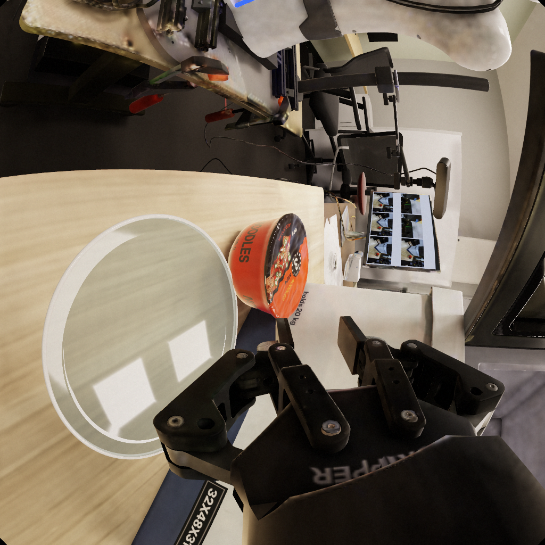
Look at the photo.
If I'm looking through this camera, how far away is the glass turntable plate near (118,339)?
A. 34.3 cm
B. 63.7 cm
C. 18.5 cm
C
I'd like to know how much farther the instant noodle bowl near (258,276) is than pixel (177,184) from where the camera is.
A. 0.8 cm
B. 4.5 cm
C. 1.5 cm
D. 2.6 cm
B
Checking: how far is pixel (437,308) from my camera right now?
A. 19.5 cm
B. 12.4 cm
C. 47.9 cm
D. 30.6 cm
D
